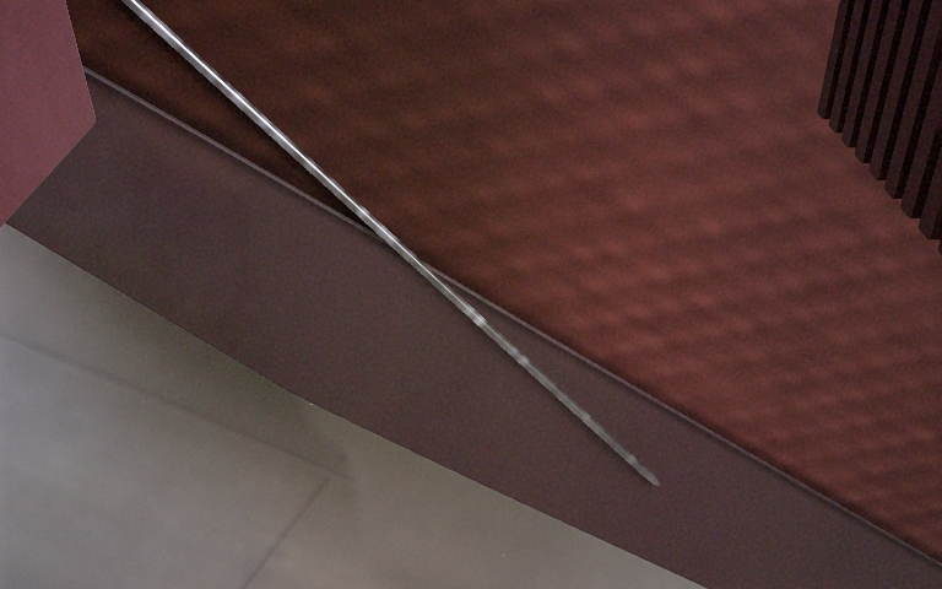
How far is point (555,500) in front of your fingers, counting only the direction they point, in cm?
7.4 cm
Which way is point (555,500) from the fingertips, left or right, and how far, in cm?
2.7 cm right
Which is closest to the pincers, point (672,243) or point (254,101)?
Point (254,101)
